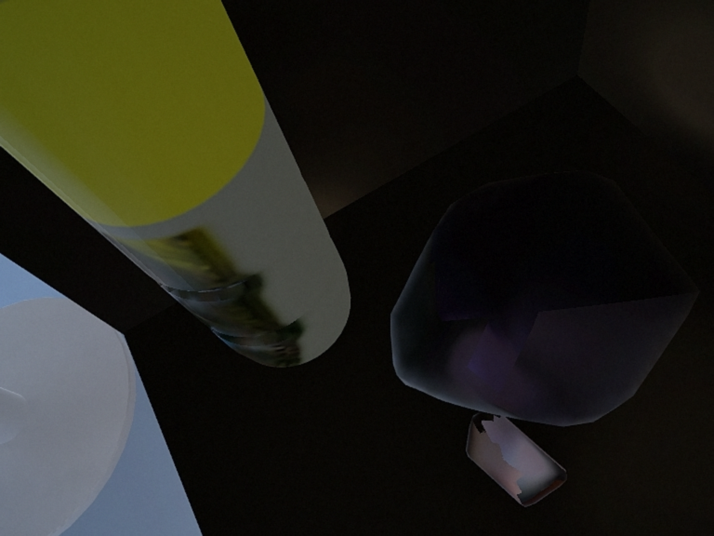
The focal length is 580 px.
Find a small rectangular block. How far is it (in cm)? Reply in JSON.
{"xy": [535, 466], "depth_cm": 24.8}
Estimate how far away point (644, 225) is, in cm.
23.2
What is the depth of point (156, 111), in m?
0.147
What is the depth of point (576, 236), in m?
0.205
